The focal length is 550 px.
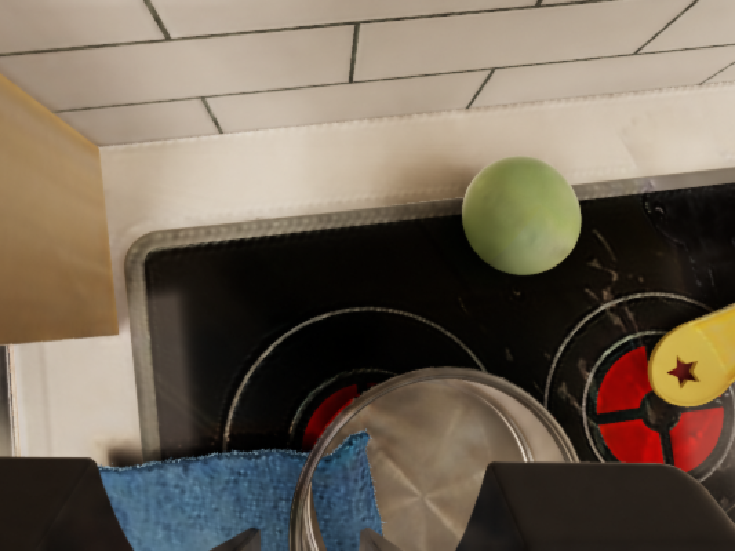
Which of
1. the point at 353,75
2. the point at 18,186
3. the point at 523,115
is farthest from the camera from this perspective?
the point at 523,115

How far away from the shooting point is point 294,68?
0.167 metres

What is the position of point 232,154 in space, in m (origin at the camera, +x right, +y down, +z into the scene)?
(-0.053, -0.047, 0.214)

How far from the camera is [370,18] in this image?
144 mm

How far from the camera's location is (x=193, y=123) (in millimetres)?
199

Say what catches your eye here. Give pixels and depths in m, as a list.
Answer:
- green ball [499, 208]: 0.178 m
- yellow dish brush [734, 349]: 0.211 m

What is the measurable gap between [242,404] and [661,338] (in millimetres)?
164

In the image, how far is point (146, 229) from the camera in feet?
0.686

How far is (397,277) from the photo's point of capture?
211 millimetres

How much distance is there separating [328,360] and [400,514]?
61 mm

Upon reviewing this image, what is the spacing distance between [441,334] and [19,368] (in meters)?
0.159

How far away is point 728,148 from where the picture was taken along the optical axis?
0.230 m

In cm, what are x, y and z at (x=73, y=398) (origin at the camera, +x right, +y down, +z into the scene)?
(-11.0, 4.6, 20.2)

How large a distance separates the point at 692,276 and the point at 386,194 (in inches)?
4.96

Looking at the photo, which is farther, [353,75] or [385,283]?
[385,283]

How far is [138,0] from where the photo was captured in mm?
123

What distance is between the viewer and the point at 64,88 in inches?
6.29

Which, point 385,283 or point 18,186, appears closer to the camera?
point 18,186
